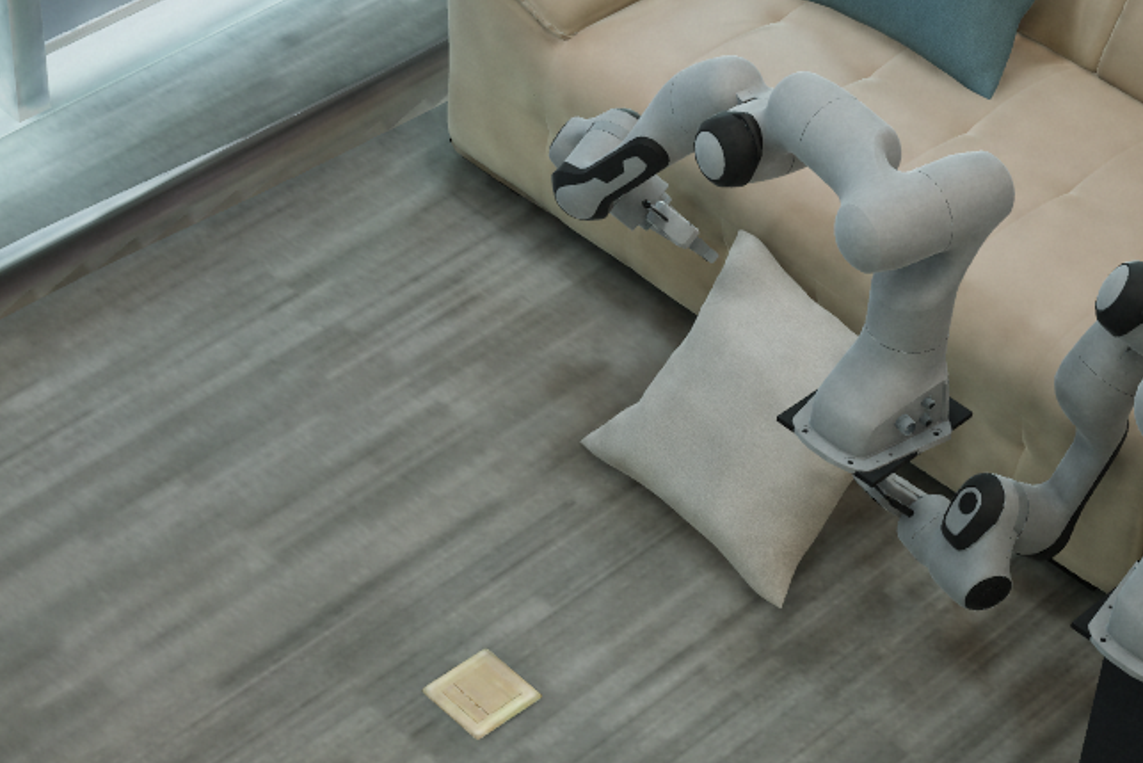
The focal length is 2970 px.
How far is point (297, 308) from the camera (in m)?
4.737
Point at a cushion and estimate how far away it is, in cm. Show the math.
Pixel: (685, 433)
Endpoints: (685, 519), (835, 318)
Apparent size = sqrt((835 - 685)^2 + (519 - 318)^2) = 251 px
True size ≈ 36.6 cm
Distance from the camera = focal length * true size / apparent size = 2970 * 36.6 / 251 = 433.1 cm
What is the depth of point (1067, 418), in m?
4.132
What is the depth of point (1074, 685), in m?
4.196
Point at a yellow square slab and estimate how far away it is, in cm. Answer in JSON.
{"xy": [432, 694], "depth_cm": 412.9}
